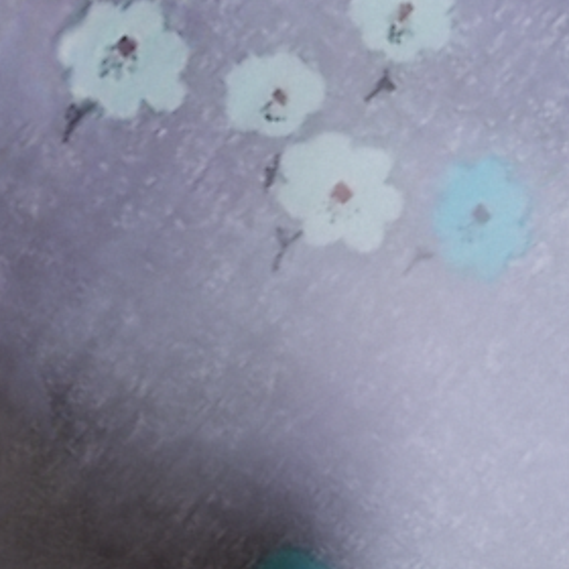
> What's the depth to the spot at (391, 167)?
14.3 cm
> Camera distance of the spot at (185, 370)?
13.9 cm
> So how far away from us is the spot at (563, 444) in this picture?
15.2 cm
